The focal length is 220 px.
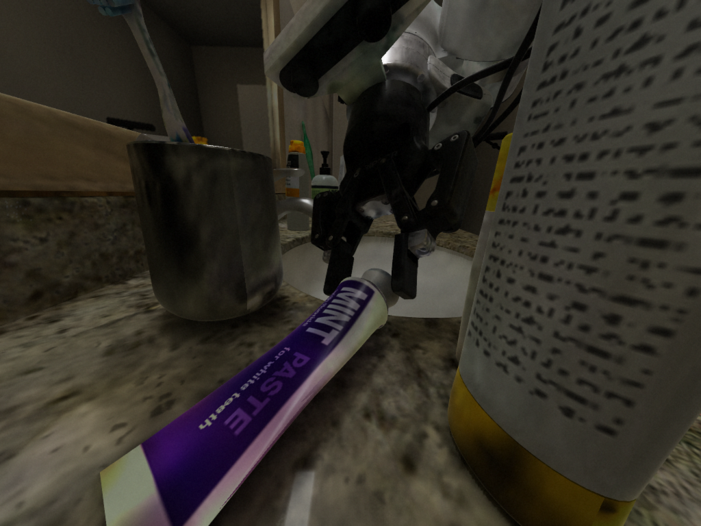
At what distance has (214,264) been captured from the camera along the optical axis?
13.0cm

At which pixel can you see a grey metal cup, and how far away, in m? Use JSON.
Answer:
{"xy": [237, 272], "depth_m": 0.138}

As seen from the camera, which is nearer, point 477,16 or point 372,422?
point 372,422

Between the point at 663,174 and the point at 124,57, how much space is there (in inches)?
15.40

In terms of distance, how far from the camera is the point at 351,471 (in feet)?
0.25

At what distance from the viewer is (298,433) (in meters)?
0.09

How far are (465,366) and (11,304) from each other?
27.4 cm

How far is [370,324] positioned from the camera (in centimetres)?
11.6

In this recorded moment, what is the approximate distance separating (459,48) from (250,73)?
48.1cm

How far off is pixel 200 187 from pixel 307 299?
0.11 meters

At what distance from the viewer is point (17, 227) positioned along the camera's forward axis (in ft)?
0.49

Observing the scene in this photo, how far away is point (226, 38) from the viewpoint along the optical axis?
15.64 inches

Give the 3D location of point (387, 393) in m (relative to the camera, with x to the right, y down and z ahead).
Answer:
(0.018, 0.062, 0.106)

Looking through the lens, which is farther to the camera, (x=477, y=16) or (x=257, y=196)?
(x=477, y=16)

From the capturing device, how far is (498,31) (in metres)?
0.19

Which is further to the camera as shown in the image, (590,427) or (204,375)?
(204,375)

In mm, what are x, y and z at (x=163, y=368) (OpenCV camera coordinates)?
(-97, 55, 115)

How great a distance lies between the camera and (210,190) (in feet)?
0.40
